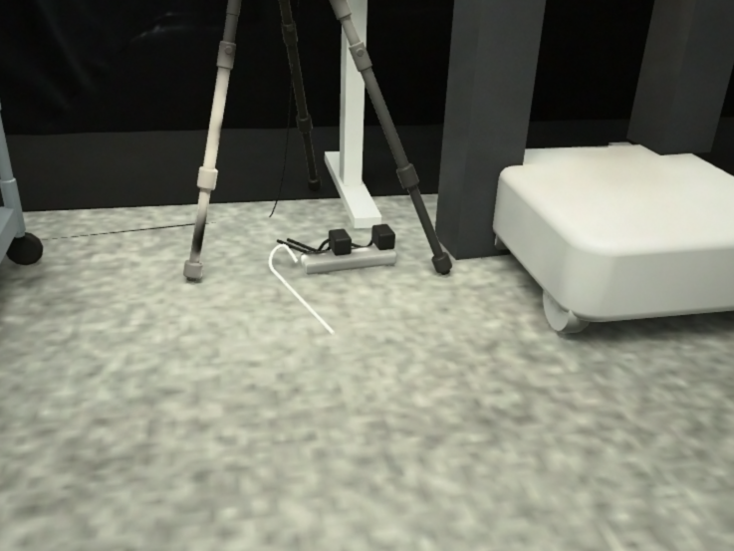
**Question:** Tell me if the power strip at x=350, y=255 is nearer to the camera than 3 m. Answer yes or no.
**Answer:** Yes.

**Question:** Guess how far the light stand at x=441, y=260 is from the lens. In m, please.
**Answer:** 1.63

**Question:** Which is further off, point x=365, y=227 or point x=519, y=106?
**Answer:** point x=365, y=227

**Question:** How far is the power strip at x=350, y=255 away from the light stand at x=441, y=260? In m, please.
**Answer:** 0.21

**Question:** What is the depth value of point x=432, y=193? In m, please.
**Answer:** 2.10

